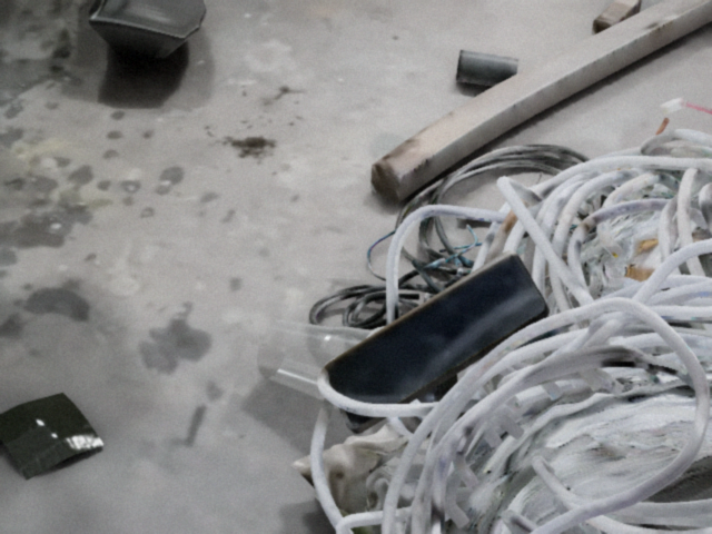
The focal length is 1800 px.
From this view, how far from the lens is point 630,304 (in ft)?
3.864

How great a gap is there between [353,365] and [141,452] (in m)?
0.201

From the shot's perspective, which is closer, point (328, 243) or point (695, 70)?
point (328, 243)

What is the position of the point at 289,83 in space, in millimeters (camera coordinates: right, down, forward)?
(-67, -185, 1820)

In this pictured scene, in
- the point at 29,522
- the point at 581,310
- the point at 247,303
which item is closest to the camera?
the point at 581,310

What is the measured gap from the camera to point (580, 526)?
118.1cm

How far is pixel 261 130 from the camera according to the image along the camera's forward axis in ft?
5.767

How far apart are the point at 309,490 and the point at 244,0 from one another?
2.312ft

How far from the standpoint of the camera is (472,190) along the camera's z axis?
170.5 cm

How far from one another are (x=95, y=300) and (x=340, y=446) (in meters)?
0.303

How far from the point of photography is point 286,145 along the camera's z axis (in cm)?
174.2

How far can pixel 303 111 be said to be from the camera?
1785 millimetres

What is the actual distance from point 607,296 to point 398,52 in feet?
2.075

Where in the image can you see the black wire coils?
(461, 176)

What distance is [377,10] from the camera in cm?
193.3

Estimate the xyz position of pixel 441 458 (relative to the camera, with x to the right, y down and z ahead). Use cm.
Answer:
(5.7, 12.8, 119.8)

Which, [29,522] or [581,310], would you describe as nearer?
[581,310]

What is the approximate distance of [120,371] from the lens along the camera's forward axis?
1494 millimetres

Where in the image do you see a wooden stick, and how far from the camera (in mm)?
(575, 72), 1811 mm
